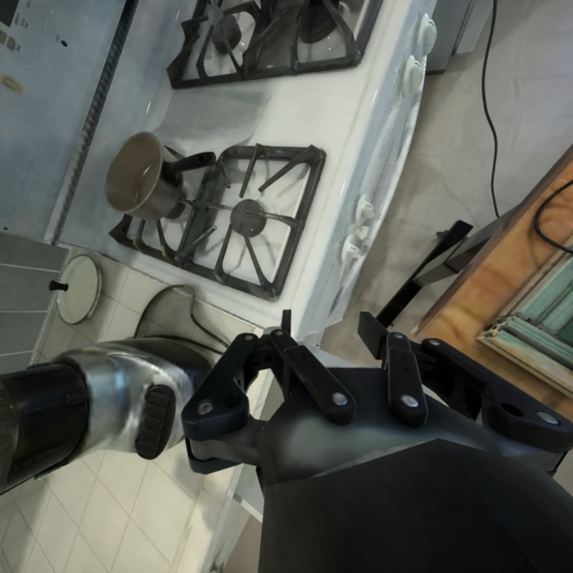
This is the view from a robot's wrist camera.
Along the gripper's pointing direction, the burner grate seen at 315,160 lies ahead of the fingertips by 20.3 cm.
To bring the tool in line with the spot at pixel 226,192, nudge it left.
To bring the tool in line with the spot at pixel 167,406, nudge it left.
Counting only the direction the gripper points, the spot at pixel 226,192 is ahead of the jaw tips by 30.2 cm.
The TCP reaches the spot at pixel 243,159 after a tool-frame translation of 12.3 cm left, 20.5 cm up and 28.0 cm forward.
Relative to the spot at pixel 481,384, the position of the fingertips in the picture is higher.
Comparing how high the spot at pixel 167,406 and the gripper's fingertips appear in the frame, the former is lower.
